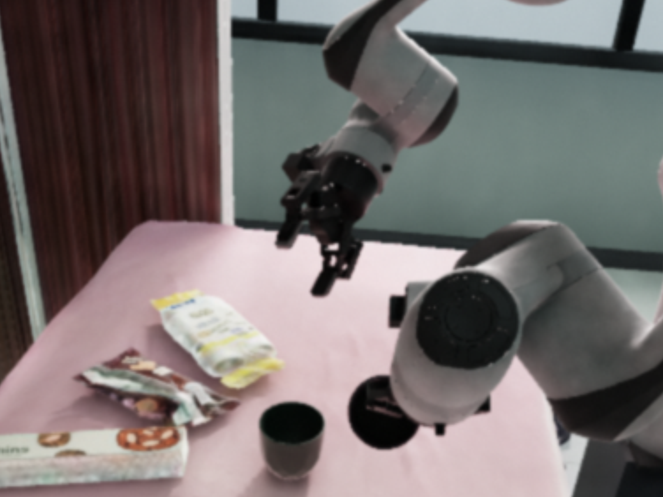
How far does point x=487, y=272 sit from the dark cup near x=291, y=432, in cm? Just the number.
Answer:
47
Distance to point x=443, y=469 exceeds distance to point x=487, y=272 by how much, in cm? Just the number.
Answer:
39
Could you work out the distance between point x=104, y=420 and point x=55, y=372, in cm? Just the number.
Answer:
13
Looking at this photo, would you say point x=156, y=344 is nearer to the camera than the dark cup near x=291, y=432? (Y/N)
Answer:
N
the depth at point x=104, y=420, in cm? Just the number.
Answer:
97
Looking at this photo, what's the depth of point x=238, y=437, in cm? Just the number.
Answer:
95
